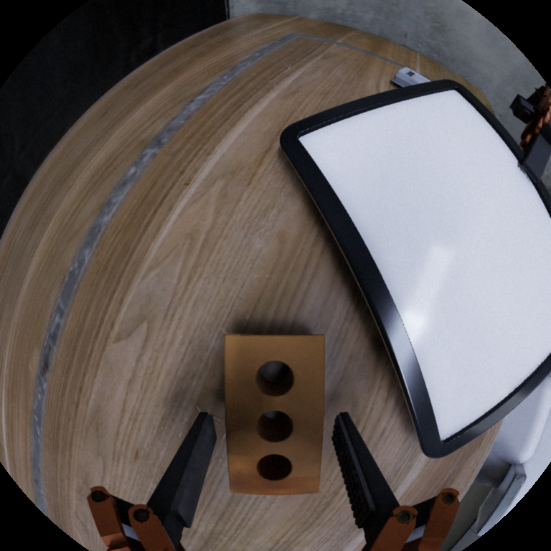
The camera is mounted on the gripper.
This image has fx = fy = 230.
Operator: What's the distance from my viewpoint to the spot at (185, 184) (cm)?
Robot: ~18.0 centimetres
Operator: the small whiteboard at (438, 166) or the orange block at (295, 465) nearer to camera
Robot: The orange block
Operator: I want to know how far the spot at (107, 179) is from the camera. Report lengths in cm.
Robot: ~18.6 centimetres
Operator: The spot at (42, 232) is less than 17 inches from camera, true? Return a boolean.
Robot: True
